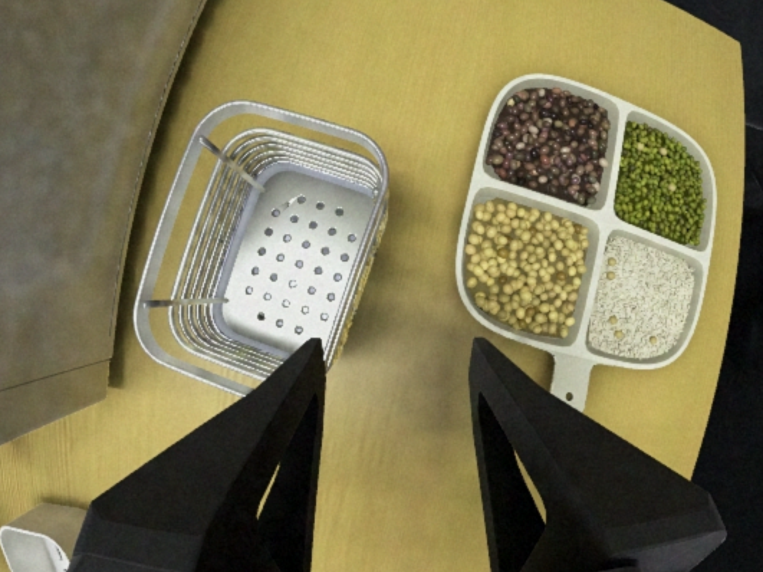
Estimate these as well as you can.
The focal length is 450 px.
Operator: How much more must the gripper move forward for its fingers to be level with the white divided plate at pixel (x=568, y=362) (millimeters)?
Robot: 84mm
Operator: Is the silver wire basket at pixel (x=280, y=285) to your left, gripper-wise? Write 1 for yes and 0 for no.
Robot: 1
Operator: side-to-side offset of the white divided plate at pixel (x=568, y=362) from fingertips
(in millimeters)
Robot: right 92mm
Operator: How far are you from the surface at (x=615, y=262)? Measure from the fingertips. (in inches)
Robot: 7.0in
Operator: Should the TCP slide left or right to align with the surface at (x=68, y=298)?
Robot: left
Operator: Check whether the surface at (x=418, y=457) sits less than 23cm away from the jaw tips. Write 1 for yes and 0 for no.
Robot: 1
